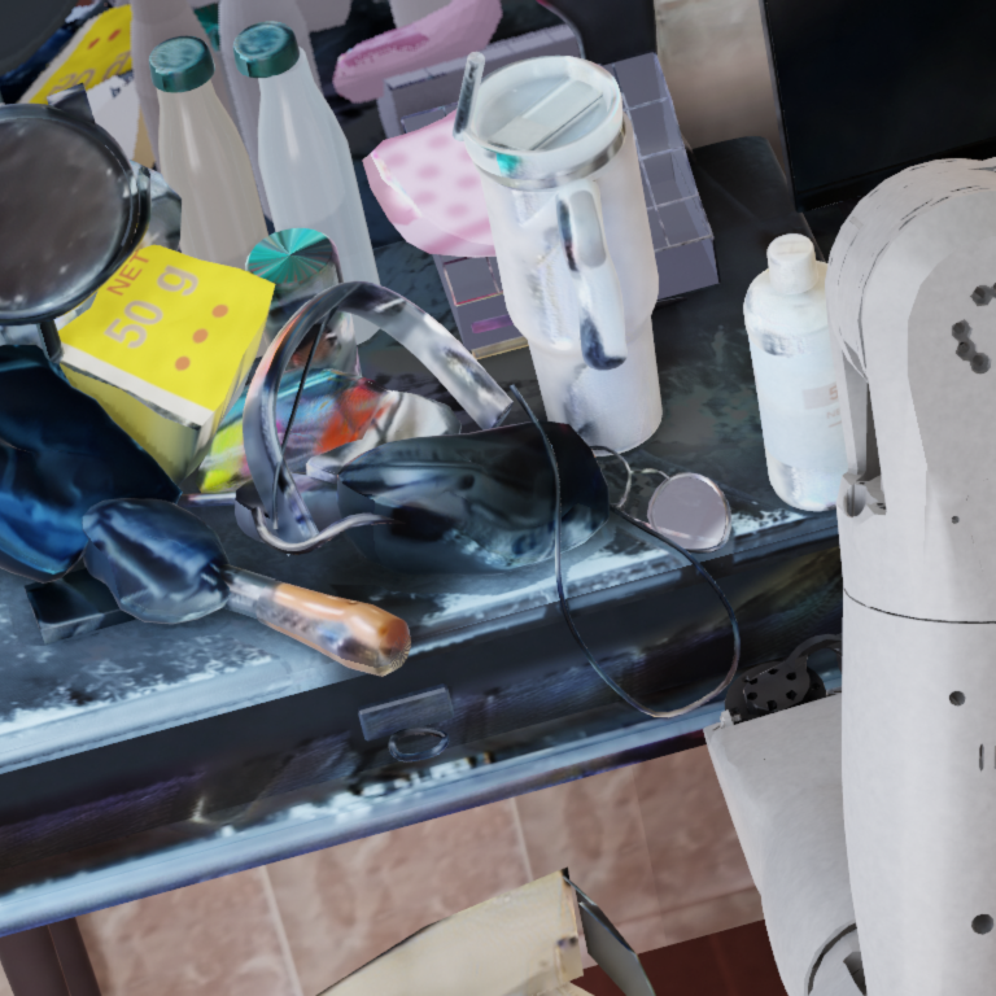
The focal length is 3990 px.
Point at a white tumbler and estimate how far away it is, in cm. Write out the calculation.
Position in the image: (599, 314)
Endpoints: (507, 309), (657, 274)
Size in the image = sqrt((657 - 507)^2 + (309 - 274)^2) = 154 px
True size: about 9.9 cm
Depth = focal length * true size / size in the image = 3990 * 9.9 / 154 = 256.5 cm
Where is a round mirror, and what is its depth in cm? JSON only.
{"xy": [8, 257], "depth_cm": 259.7}
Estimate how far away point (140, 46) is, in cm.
269.4
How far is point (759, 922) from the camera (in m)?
3.396
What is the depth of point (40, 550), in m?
2.610
